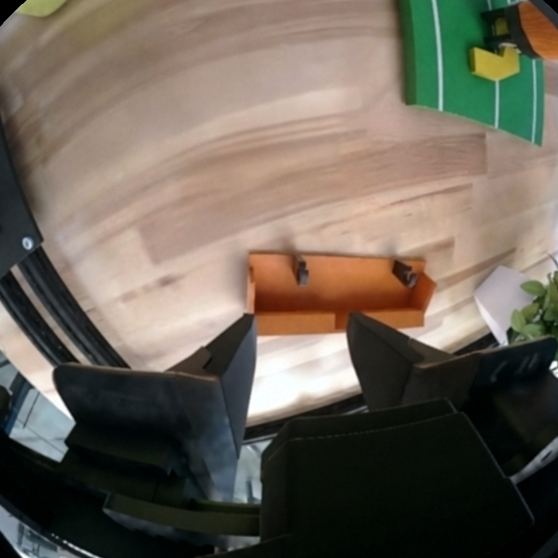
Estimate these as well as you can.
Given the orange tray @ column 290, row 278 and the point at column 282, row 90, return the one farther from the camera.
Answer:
orange tray @ column 290, row 278
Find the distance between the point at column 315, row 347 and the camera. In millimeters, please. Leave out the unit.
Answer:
242
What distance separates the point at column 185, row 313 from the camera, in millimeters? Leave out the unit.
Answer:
203
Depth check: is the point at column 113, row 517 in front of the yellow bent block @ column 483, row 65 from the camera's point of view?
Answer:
yes
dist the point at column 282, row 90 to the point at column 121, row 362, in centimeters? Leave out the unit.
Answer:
25.7
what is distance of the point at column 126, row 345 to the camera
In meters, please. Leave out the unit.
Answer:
0.212
